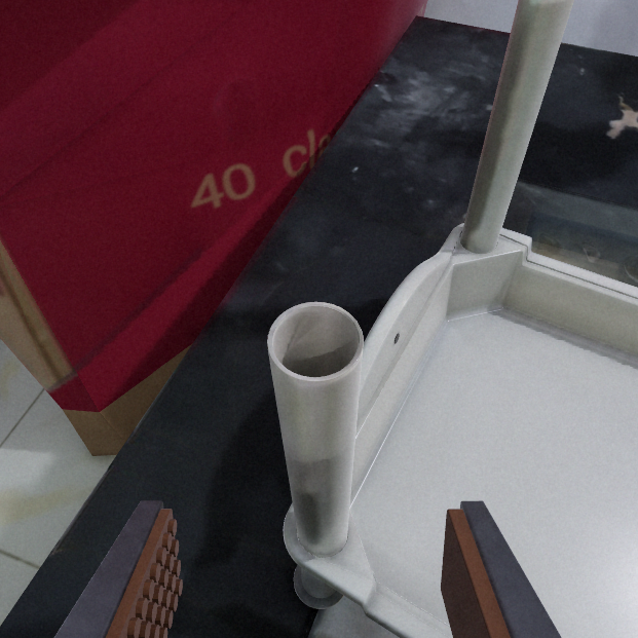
Input: Please report how much more distance separates the camera from the spot at (x=567, y=151) than from the spot at (x=449, y=337). Use a full sentence.
Output: Measured from the camera, the spot at (x=567, y=151) sits behind the spot at (x=449, y=337) by 7.4 in.
Input: How much extra distance from the camera does the spot at (x=233, y=34) have compared with the spot at (x=545, y=594)? Use a full sentence.
Output: Compared with the spot at (x=545, y=594), the spot at (x=233, y=34) is farther from the lens by 8.5 in.
Input: From the camera's point of view, which is nearer: the white hollow tube @ (x=303, y=352) or the spot at (x=44, y=381)? Use a full sentence.
Output: Measured from the camera, the closer of the white hollow tube @ (x=303, y=352) and the spot at (x=44, y=381) is the white hollow tube @ (x=303, y=352).
